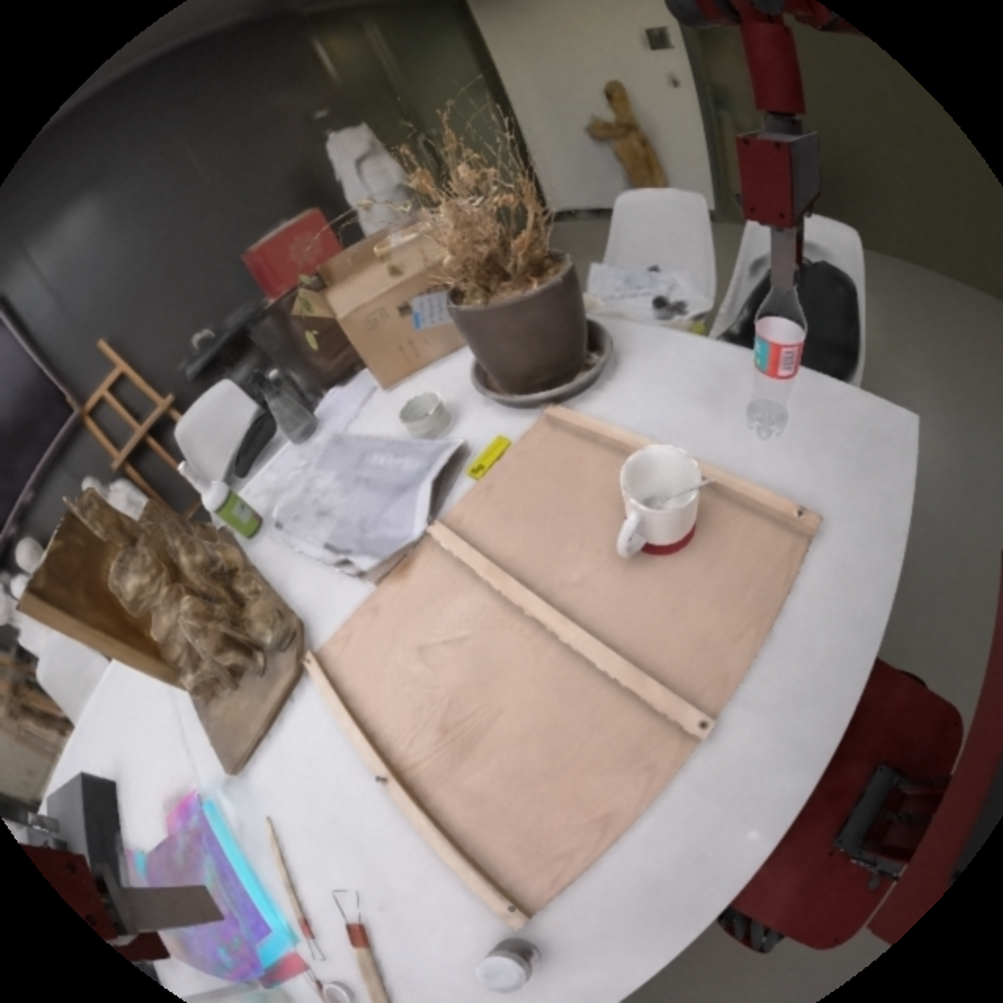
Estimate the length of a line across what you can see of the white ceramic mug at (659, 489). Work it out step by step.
Physical span ≈ 11.1 cm
Opposite edges: (656, 545), (663, 445)
Span in pixels = √((663 - 656)² + (545 - 445)²) = 100 px
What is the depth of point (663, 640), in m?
0.393
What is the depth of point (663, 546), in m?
0.453
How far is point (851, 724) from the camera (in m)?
0.471
